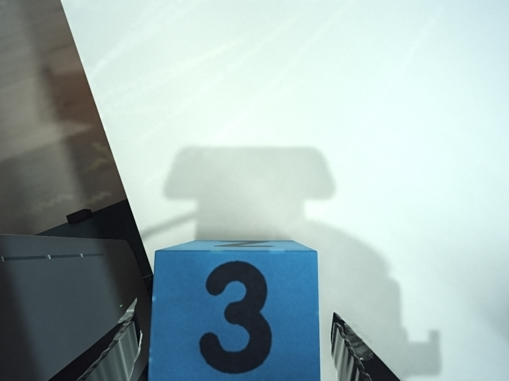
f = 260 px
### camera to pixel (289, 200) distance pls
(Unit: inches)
5.2

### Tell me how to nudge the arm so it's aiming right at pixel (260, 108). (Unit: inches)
0.4 right; 2.9 up

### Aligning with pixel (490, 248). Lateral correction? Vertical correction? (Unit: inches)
4.9 right; 0.4 up

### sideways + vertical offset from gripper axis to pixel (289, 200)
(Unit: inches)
1.0 right; 1.2 up

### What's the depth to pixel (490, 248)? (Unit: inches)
5.1

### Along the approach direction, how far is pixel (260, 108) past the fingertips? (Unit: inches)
2.7

